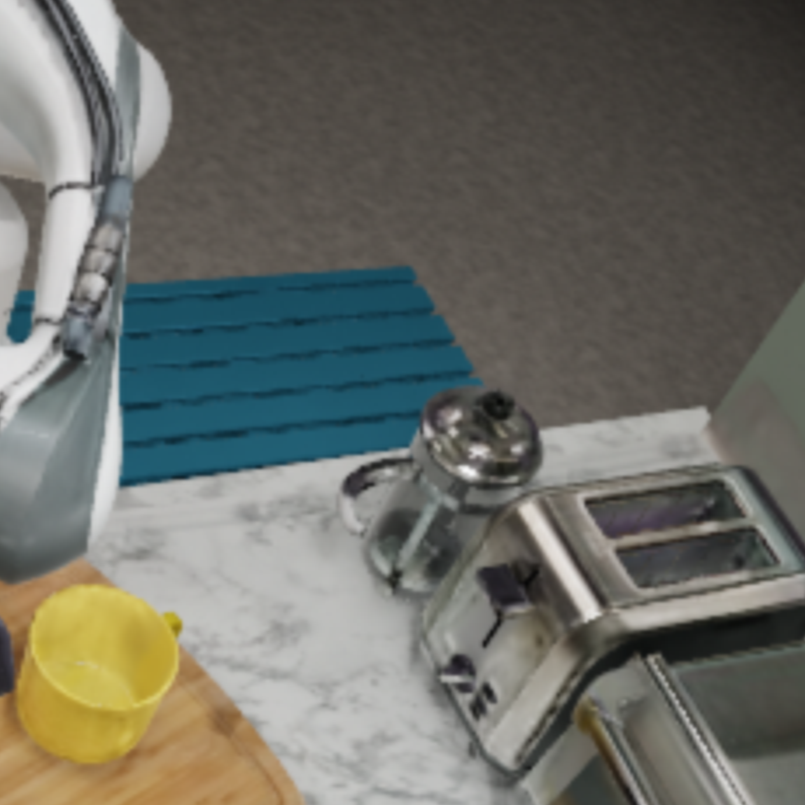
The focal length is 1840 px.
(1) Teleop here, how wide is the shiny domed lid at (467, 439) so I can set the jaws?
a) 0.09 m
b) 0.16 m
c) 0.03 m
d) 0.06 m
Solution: a)
